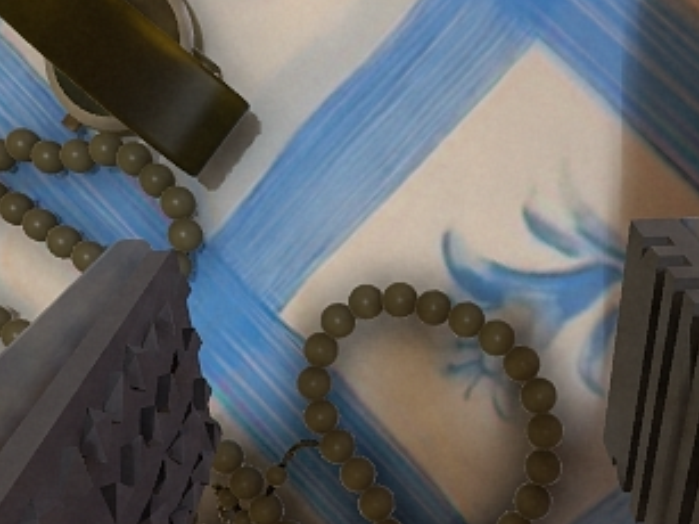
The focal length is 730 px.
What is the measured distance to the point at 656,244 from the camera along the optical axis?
0.195ft

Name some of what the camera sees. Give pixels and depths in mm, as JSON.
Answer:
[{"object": "black watch", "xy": [133, 74], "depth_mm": 171}]

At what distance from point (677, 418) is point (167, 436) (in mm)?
40

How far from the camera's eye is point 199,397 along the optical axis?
2.70 inches

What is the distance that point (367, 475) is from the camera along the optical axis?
0.549 ft

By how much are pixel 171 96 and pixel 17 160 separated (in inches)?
2.46

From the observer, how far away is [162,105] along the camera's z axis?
0.559 feet

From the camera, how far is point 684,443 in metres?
0.050

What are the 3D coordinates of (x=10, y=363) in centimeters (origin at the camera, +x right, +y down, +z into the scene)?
(-2.1, 0.7, 4.8)

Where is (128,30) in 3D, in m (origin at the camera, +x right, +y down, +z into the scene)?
(-0.047, -0.049, 0.172)

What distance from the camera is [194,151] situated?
0.566 ft

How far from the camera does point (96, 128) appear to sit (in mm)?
196

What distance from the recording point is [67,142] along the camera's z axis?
197 mm

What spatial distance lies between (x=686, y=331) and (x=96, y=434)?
0.130ft
